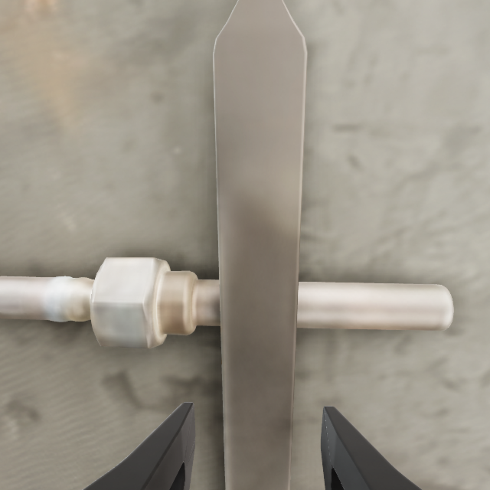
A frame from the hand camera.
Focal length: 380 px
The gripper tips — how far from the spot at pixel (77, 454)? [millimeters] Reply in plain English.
Roughly 75 mm.

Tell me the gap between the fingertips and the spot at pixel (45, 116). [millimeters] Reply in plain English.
It's 111 mm.

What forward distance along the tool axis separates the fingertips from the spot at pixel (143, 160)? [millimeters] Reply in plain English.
34 mm or so.

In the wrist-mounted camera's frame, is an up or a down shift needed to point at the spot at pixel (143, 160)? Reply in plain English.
Shift up.

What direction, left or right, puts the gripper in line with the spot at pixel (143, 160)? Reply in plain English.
Confirmed: left.

